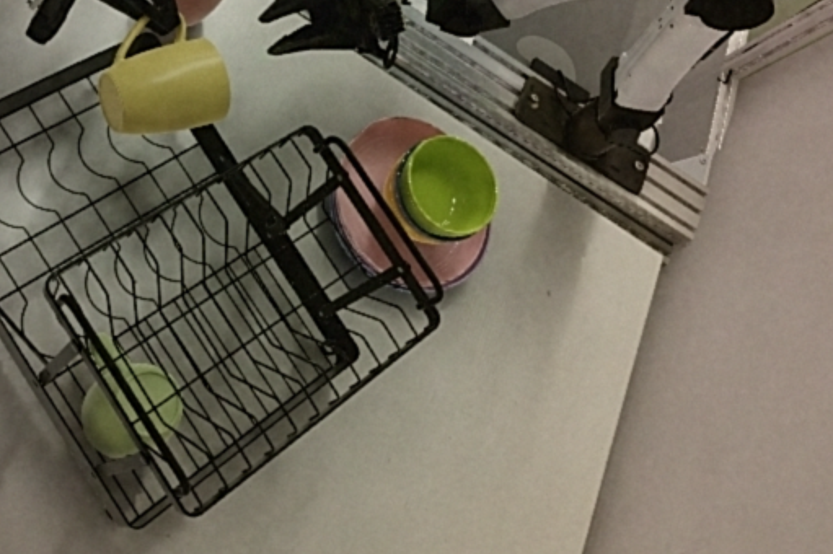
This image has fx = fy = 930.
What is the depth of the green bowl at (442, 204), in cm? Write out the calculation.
Physical size ≈ 11.2 cm
Edges: (412, 151), (485, 224)
Size in pixels = √((485 - 412)² + (224 - 151)²) = 103 px
Depth = focal length · physical size / size in pixels = 930 · 11.2 / 103 = 101.1 cm
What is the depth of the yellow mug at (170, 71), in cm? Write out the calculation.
Physical size ≈ 11.7 cm
Edges: (98, 82), (224, 64)
Size in pixels = √((224 - 98)² + (82 - 64)²) = 127 px
Depth = focal length · physical size / size in pixels = 930 · 11.7 / 127 = 85.7 cm
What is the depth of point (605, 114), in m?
1.101
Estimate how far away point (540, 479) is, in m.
1.047
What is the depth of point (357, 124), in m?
1.121
